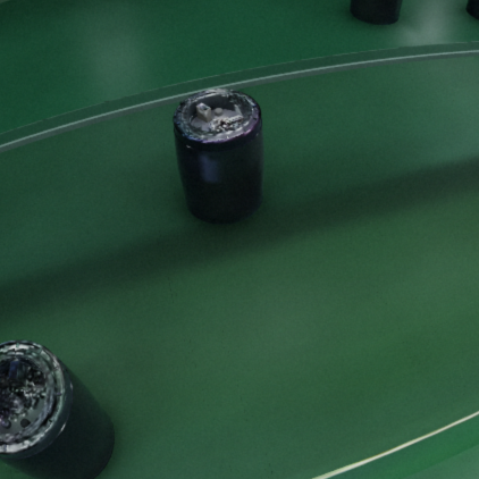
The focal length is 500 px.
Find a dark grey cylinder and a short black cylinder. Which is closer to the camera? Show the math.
Dark grey cylinder: pixel (35, 423), depth ≈ 22.8 cm
Short black cylinder: pixel (235, 191), depth ≈ 38.1 cm
Depths: 22.8 < 38.1
Answer: dark grey cylinder
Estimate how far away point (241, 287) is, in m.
0.382
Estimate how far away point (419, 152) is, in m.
0.467
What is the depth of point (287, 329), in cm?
36.3
